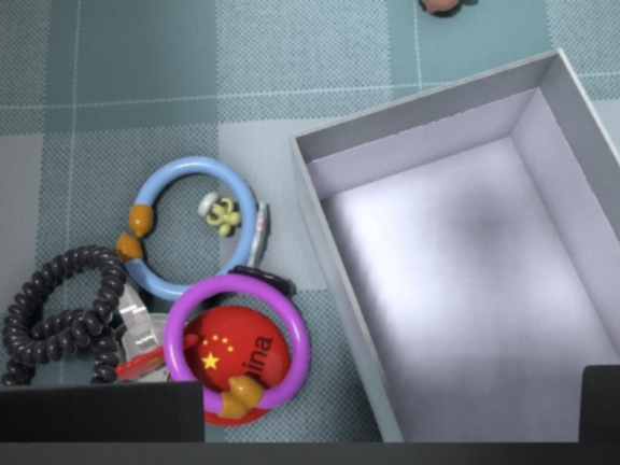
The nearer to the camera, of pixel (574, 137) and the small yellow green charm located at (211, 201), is pixel (574, 137).
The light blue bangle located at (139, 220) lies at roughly 26 cm from the camera.
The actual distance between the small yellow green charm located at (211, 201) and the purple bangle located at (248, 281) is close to 4 cm.
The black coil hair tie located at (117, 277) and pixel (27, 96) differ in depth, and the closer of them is the black coil hair tie located at (117, 277).
